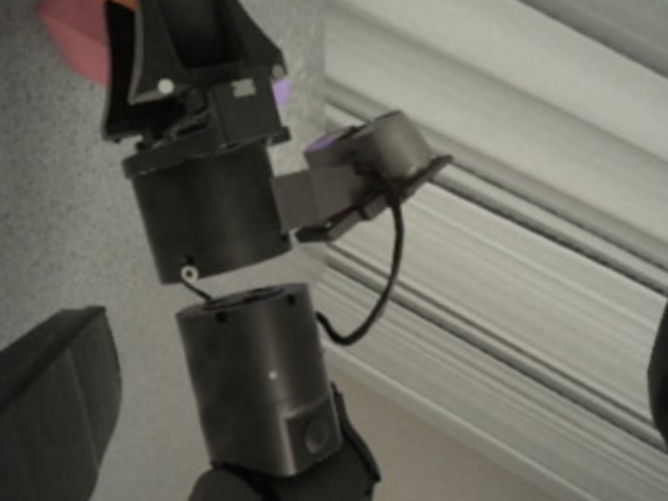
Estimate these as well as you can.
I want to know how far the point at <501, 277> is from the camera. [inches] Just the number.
44.9
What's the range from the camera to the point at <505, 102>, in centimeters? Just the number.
82.0
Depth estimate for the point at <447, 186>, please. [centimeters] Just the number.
102.5
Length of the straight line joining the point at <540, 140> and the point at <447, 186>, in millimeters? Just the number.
221
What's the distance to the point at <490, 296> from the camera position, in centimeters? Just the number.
122.4
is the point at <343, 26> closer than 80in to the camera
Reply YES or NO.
YES.
